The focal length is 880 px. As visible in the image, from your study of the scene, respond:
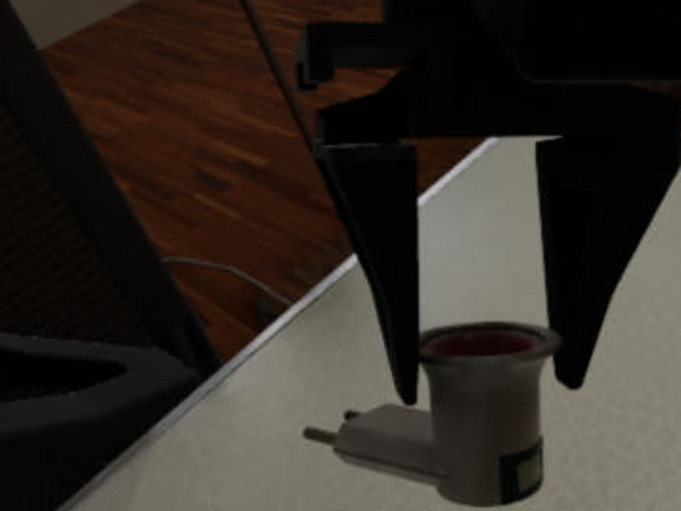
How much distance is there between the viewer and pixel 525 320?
617 mm

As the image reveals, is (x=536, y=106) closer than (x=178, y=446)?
Yes

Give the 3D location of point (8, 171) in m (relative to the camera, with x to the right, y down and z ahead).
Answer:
(-0.270, -0.071, 0.790)

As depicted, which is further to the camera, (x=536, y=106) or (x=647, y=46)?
(x=536, y=106)

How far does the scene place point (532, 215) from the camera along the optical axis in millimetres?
705

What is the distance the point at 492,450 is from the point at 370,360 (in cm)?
39.8

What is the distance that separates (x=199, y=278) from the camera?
7.055ft

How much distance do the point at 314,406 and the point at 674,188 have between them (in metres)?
0.32

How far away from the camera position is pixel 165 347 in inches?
36.80

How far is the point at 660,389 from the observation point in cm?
52.7

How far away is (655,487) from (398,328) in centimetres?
31.3

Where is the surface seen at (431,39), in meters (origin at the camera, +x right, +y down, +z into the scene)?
(0.022, -0.052, 0.210)

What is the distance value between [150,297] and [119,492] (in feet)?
0.98

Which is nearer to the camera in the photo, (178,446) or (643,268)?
(643,268)

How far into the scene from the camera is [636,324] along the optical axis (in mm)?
574

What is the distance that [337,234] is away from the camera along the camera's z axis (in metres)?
2.10

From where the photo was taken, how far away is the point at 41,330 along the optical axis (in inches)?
33.37
